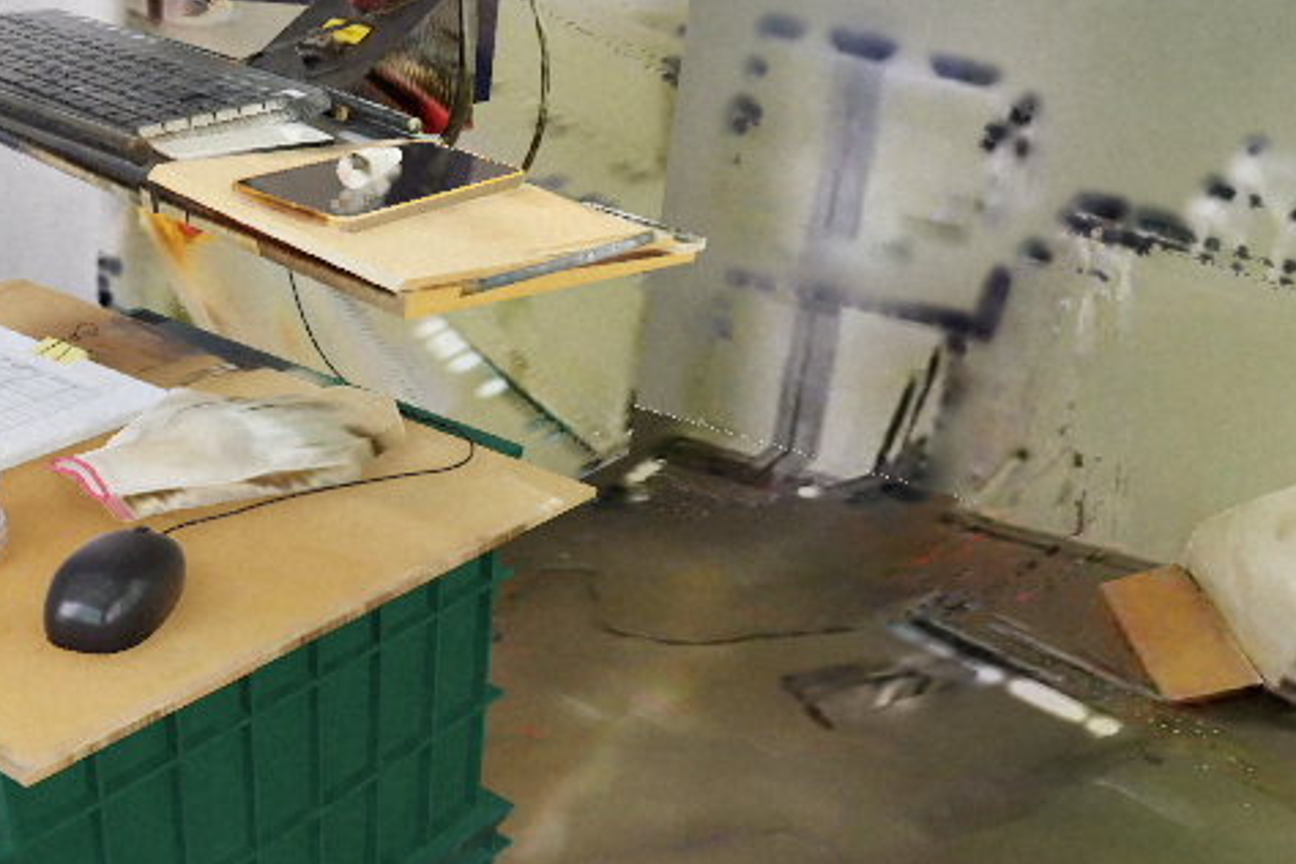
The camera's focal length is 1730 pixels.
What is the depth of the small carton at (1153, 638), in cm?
213.0
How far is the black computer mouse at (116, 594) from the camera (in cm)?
89.6
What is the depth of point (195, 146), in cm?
100.0
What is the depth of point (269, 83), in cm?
109.6
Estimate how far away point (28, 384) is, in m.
1.168
